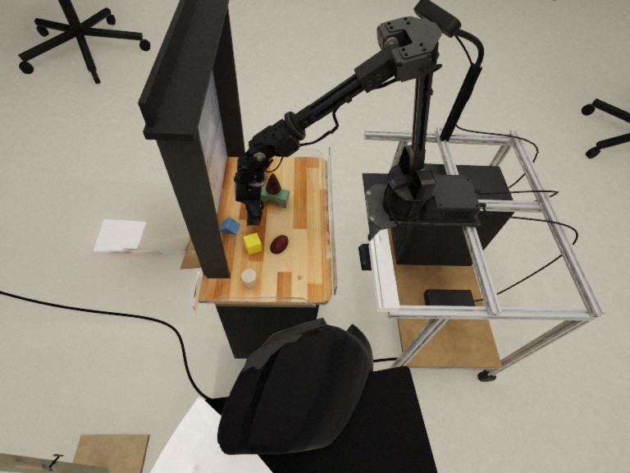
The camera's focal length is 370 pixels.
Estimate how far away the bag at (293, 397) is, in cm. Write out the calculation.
Real size ≈ 20.2 cm
Endpoints: (265, 454), (330, 325)
Size in the image = sqrt((330 - 265)^2 + (454 - 325)^2) = 144 px
Depth = focal length * real size / size in the image = 370 * 20.2 / 144 = 51.9 cm
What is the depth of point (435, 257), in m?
1.167
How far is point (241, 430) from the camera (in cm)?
54.5
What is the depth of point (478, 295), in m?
1.163
